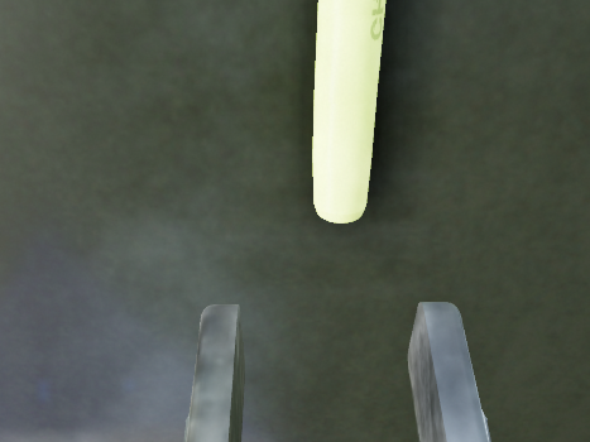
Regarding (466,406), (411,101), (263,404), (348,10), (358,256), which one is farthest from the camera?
(263,404)

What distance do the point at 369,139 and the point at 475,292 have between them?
61mm

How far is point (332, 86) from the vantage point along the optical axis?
0.138m

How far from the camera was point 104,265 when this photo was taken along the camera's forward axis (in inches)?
6.90

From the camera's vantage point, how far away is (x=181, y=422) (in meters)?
0.205

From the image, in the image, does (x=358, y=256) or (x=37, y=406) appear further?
(x=37, y=406)

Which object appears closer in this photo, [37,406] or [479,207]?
[479,207]

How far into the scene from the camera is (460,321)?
109mm

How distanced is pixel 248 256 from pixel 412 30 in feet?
0.232

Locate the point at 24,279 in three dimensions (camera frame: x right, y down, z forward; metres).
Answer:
(-0.074, 0.016, 0.178)

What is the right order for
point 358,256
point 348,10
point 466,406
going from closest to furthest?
point 466,406 → point 348,10 → point 358,256

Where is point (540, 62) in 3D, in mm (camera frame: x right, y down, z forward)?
(56, -36, 148)

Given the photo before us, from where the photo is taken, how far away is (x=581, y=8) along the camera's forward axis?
0.142 metres

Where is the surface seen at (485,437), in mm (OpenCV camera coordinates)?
(28, 31, 94)

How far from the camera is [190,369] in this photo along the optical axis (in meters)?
0.194

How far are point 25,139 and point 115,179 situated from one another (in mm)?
23

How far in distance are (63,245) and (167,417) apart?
0.218ft

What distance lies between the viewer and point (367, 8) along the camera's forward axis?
0.129 metres

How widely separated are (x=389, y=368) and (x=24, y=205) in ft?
0.365

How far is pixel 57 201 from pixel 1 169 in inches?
0.59

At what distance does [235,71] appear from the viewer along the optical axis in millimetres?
149

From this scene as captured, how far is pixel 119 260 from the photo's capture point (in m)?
0.175

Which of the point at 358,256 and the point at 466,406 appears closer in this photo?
the point at 466,406
